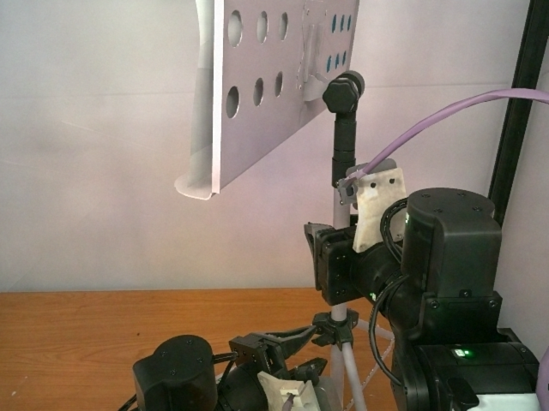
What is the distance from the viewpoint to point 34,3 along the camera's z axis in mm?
737

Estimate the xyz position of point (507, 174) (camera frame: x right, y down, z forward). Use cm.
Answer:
(46.0, -6.2, 82.9)

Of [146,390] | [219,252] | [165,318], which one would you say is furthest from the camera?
[219,252]

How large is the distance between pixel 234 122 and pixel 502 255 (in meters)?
0.806

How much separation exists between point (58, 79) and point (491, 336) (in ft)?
2.700

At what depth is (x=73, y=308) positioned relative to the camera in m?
0.945

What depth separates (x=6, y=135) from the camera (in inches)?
33.47

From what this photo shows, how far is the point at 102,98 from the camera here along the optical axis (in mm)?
809

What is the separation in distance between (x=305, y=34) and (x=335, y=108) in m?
0.071

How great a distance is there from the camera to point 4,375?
78.1cm

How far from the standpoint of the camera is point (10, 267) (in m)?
1.001

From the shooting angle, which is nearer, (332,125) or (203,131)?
(203,131)

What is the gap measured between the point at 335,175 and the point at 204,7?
0.254 metres

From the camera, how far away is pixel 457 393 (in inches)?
8.73

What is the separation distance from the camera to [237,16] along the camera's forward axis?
252 millimetres

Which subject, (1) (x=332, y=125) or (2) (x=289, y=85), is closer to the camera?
(2) (x=289, y=85)

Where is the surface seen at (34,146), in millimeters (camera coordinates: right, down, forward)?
(-491, -120, 859)
